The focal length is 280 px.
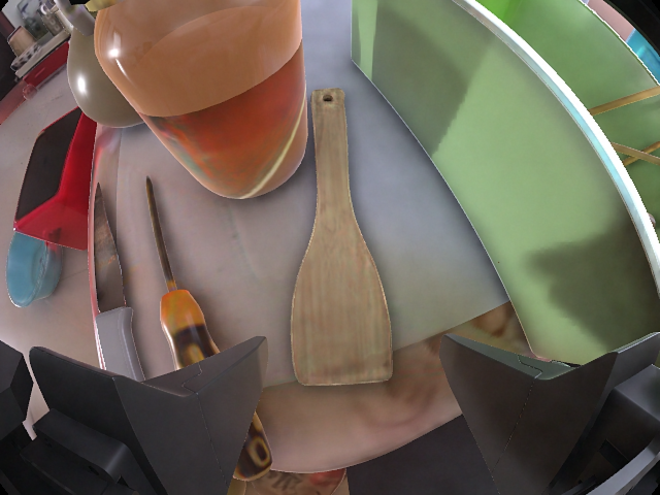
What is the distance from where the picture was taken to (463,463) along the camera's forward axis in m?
0.15

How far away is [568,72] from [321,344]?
341 millimetres

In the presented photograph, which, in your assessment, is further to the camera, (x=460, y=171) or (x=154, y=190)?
(x=154, y=190)

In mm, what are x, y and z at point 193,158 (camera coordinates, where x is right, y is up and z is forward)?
(-63, 41, 113)

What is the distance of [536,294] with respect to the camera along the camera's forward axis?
0.401ft

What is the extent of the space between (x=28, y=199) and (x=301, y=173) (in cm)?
73.3

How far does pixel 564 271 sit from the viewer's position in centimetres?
9.7

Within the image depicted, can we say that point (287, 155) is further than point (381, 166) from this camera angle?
No

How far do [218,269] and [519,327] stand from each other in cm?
19.6

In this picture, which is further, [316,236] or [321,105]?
[321,105]

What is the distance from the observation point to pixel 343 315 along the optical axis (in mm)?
147

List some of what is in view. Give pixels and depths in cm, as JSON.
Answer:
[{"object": "knife", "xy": [118, 344], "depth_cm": 13.2}, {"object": "light wooden spatula", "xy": [336, 339], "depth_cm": 14.2}, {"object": "yellow black screwdriver", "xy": [185, 312], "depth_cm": 13.0}]

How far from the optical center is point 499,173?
0.12 meters

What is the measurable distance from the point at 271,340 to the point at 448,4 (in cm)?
19.3

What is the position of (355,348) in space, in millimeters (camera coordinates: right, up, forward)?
(13, -53, 141)

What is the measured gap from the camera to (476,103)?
4.25 inches

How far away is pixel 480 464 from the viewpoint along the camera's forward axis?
13.7 cm

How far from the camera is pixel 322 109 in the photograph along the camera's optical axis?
18.2 cm
